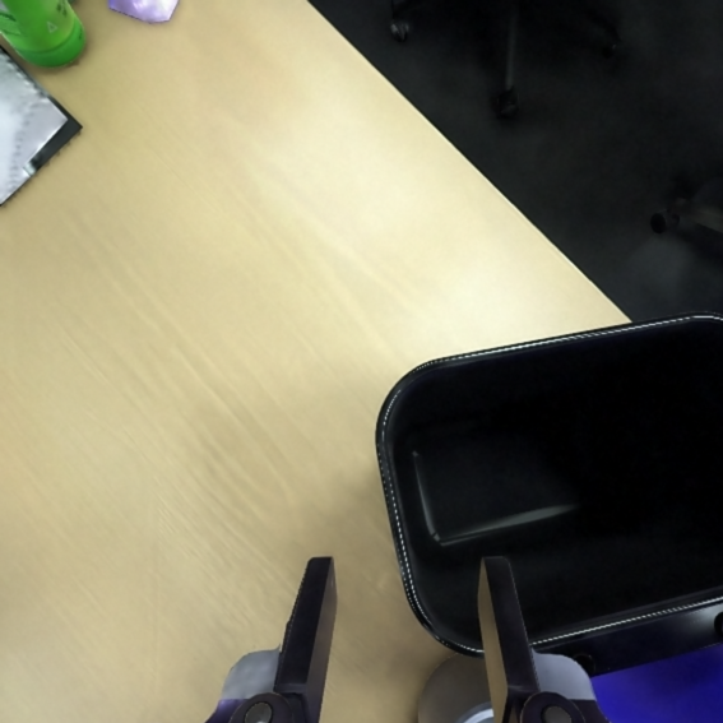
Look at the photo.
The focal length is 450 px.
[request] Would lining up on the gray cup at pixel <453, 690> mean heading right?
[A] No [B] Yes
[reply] B
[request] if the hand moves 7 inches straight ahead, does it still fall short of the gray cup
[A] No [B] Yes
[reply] A
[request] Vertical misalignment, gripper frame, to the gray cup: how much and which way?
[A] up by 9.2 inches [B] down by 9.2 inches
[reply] B
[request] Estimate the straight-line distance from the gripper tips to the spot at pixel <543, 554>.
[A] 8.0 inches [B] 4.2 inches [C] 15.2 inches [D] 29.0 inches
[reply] A
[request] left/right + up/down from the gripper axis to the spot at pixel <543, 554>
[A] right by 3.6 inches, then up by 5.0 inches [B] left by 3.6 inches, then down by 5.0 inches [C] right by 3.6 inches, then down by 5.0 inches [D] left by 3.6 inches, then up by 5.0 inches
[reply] C
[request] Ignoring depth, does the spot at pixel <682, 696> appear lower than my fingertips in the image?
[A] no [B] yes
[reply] B
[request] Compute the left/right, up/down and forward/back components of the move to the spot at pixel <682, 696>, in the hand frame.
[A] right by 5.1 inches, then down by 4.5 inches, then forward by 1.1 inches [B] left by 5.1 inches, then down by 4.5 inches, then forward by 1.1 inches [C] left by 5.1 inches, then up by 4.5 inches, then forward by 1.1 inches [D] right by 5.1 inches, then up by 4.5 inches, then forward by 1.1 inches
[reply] A
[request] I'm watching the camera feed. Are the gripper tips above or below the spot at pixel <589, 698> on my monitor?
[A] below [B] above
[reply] B
